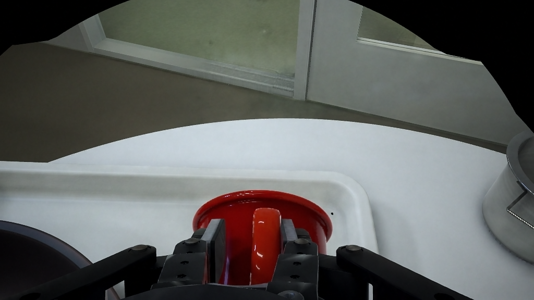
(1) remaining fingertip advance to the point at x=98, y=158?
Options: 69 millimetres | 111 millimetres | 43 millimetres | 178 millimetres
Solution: 178 millimetres
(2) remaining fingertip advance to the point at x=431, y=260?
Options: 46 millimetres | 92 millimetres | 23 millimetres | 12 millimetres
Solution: 92 millimetres
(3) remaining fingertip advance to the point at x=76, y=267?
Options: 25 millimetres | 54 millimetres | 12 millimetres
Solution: 25 millimetres
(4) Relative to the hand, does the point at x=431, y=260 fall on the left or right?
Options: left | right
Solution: right
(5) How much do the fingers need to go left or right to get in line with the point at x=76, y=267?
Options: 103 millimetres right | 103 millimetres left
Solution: 103 millimetres left
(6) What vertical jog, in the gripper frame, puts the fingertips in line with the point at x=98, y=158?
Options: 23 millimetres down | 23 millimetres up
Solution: 23 millimetres up
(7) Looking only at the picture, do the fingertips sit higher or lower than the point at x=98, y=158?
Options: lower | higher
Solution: lower
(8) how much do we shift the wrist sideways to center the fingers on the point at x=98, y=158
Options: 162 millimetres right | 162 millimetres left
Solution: 162 millimetres left
